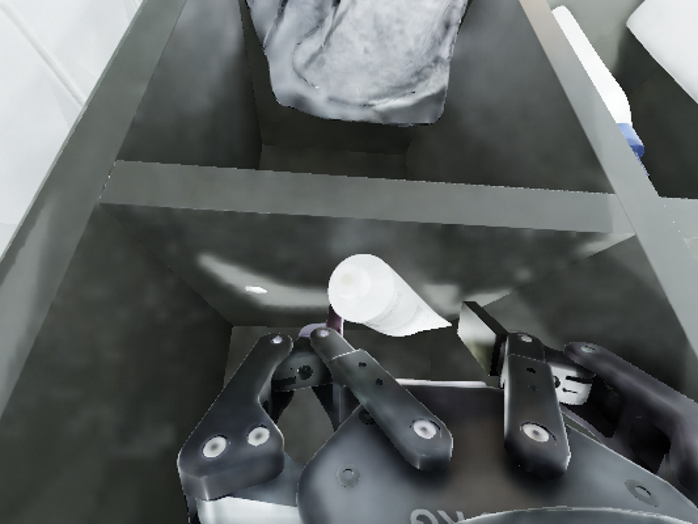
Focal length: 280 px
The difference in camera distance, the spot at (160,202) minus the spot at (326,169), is -27.0 cm.
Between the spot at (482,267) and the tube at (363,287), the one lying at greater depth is the spot at (482,267).
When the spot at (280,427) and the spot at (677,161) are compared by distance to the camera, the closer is the spot at (280,427).
